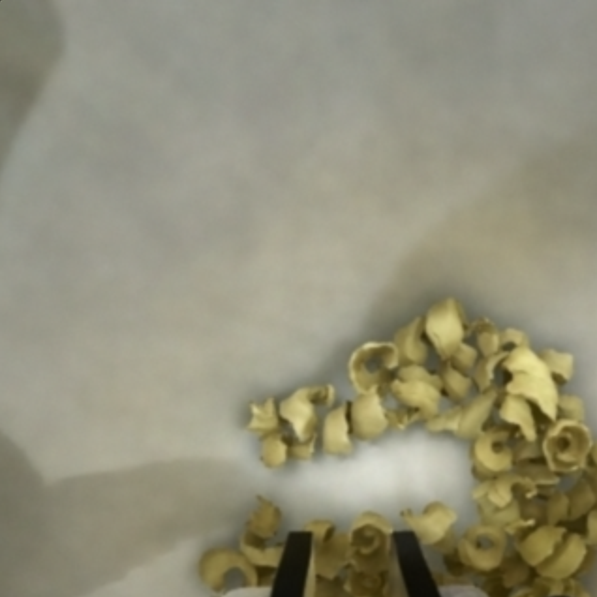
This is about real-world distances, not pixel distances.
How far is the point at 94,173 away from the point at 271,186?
3.9 cm

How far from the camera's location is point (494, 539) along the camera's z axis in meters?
0.081

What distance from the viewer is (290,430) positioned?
0.395 feet

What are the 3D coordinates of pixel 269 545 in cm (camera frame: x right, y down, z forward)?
(-1.5, 10.0, 10.9)

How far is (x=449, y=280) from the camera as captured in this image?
0.104 metres

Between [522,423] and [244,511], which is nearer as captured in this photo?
[522,423]

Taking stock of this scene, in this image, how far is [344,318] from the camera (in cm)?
11.4

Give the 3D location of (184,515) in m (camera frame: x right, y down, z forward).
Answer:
(-0.045, 0.078, 0.100)

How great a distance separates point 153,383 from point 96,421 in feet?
0.069

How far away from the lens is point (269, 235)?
0.279ft

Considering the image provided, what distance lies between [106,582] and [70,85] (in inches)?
5.13

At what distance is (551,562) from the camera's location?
0.062 metres

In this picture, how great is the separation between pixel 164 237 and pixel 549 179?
9.5 centimetres

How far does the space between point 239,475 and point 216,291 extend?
7.5 centimetres

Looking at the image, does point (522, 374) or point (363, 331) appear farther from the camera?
point (363, 331)

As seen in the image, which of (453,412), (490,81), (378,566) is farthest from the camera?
(453,412)

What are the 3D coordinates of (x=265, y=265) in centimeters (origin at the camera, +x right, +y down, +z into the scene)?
(-0.9, -0.9, 9.2)

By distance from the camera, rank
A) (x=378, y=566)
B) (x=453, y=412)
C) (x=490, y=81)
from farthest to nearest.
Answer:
(x=453, y=412) → (x=378, y=566) → (x=490, y=81)

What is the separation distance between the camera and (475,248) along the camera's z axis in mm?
92

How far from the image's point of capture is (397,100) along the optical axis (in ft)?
0.195

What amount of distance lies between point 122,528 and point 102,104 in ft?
0.381

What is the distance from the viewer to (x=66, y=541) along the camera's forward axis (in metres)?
0.063

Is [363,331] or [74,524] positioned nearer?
[74,524]
